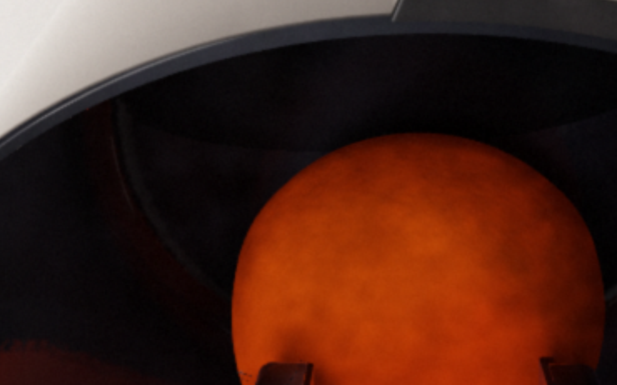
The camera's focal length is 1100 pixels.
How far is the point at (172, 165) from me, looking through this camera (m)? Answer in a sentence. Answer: The estimated depth of the point at (172, 165) from the camera is 0.179 meters.
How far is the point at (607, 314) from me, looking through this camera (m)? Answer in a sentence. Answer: Along the camera's viewing axis, the point at (607, 314) is 0.187 meters out.
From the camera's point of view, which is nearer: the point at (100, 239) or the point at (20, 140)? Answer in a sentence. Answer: Checking the point at (100, 239) against the point at (20, 140), the one with less depth is the point at (20, 140).
